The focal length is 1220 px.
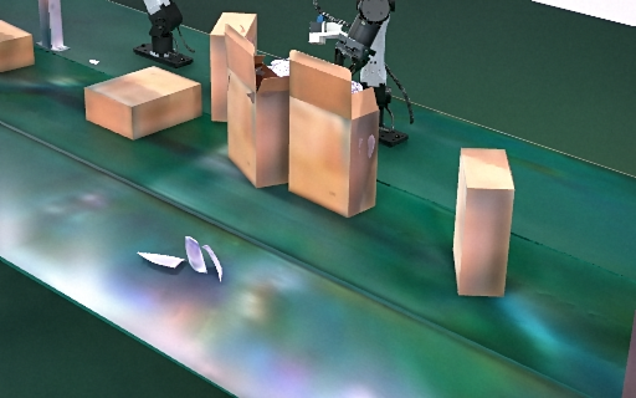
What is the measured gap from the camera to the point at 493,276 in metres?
2.370

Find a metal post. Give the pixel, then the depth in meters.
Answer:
(54, 19), 3.607 meters

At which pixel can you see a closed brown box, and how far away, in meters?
(128, 110), 3.019 meters

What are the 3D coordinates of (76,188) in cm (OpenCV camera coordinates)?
(-55.1, -2.4, 278.0)

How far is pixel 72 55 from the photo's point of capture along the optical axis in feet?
11.787

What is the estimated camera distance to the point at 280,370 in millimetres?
2136

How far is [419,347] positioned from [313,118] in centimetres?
66.4

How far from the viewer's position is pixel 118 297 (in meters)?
2.347

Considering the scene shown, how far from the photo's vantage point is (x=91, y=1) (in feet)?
13.372

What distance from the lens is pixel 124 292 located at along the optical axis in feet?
7.756

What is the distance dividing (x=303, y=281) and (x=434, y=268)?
276 millimetres

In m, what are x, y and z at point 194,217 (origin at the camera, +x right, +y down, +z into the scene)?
(-0.270, 0.039, 2.662)

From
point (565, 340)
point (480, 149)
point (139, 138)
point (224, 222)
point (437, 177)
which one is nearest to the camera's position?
point (565, 340)

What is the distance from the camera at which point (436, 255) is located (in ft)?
8.321

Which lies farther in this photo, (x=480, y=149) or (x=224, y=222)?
(x=224, y=222)

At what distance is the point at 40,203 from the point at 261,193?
1.623 feet

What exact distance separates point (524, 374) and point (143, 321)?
27.78 inches

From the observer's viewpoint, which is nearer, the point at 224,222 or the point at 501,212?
the point at 501,212

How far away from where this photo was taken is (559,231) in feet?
8.639
